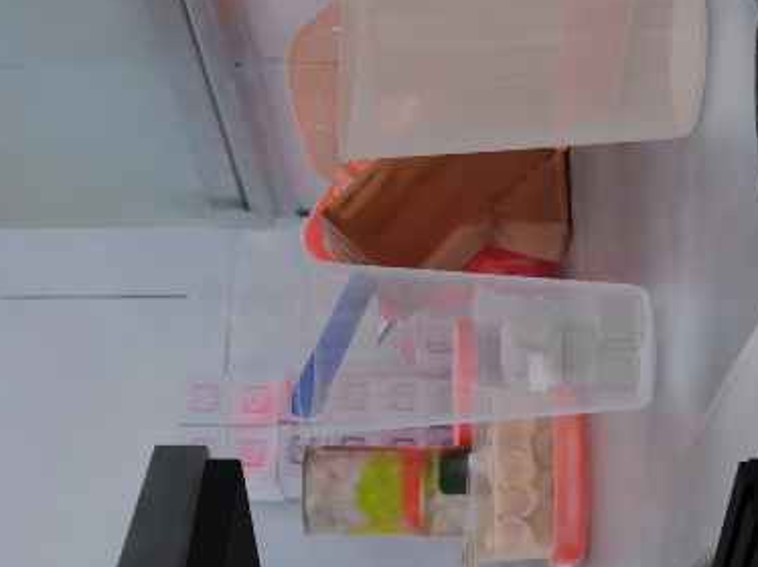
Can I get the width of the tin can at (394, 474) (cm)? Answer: Somewhere near 11.1 centimeters.
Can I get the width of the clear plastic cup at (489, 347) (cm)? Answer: Somewhere near 6.9 centimeters.
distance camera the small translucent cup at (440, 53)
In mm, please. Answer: The depth is 432 millimeters.
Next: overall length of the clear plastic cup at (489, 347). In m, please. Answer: 0.161 meters or so.
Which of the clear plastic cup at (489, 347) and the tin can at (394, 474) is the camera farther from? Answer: Probably the tin can.
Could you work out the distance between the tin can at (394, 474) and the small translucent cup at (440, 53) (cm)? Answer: Roughly 71.0 centimeters in a straight line.
